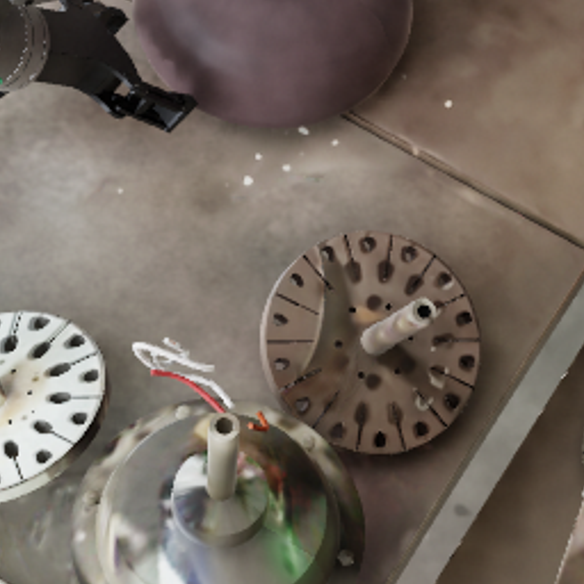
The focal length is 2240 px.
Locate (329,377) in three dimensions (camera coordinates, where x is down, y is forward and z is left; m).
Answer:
(0.051, 1.351, -0.023)

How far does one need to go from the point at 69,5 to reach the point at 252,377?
0.260 meters

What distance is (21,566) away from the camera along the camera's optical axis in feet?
4.338

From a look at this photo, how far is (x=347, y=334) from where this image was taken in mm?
1359

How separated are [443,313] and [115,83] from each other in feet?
0.830

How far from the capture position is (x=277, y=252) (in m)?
1.432

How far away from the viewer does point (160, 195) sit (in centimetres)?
144.8

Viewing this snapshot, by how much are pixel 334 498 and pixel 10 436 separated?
192 millimetres

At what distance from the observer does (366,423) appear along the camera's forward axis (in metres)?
1.352

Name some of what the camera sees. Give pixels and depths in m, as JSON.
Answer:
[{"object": "motor housing", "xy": [190, 553], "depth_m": 1.235}, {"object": "brown slotted disc", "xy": [398, 382], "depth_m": 1.362}]

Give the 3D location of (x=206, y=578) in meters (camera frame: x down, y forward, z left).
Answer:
(0.155, 1.231, 0.046)

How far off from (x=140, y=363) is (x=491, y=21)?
354 mm

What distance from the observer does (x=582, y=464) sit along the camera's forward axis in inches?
59.26

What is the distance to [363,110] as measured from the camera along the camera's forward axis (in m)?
1.487

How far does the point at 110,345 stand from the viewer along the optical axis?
1394mm
